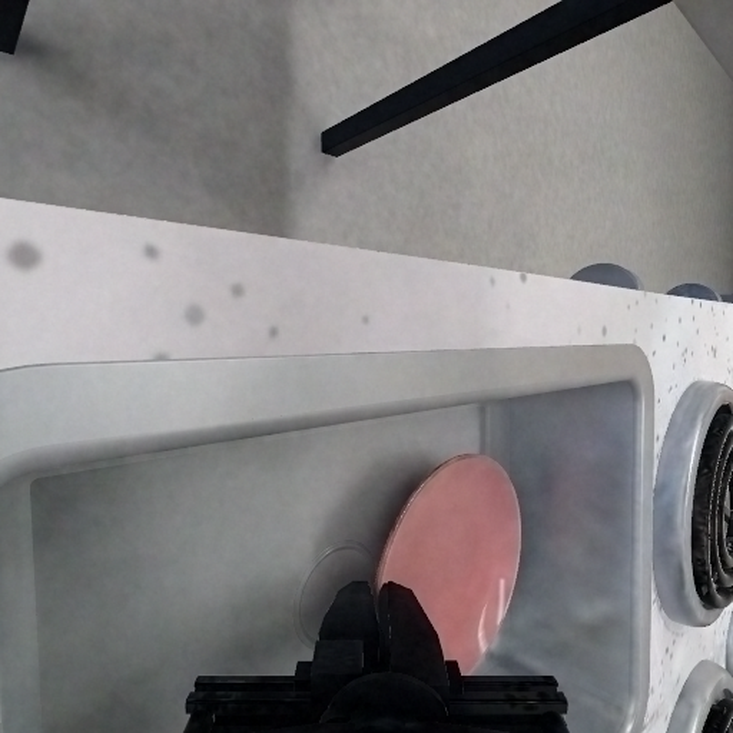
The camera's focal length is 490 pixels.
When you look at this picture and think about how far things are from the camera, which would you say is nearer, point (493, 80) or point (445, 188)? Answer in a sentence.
Between point (493, 80) and point (445, 188), the one closer to the camera is point (493, 80).
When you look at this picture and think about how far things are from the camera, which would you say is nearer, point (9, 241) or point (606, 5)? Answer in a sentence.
Between point (9, 241) and point (606, 5), the one closer to the camera is point (9, 241).
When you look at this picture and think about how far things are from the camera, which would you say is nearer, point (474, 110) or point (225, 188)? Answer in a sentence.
Between point (474, 110) and point (225, 188), the one closer to the camera is point (225, 188).
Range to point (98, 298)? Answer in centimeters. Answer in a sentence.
Point (98, 298) lies at roughly 7.5 centimeters from the camera.
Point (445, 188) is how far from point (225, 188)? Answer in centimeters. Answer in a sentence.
Measured point to point, point (225, 188) and point (445, 188) are 51.4 centimeters apart.
